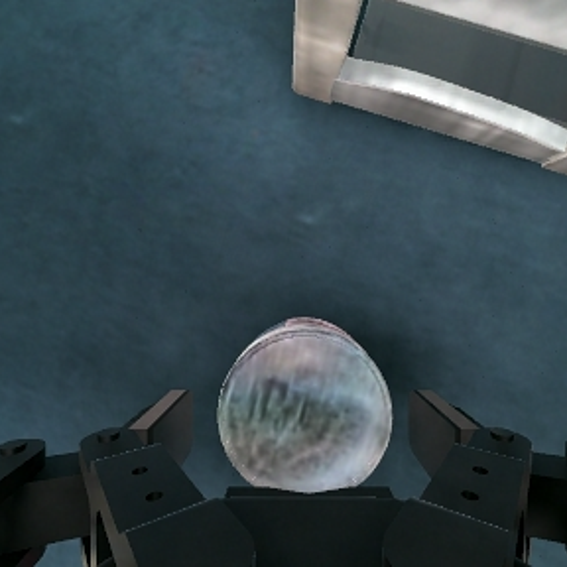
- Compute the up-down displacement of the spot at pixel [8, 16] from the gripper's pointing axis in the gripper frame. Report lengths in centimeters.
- up by 16.7 centimeters
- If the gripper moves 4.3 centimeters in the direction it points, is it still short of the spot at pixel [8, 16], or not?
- no
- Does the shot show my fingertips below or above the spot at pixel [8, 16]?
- below
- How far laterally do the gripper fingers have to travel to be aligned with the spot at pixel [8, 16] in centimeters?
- left by 12.9 centimeters
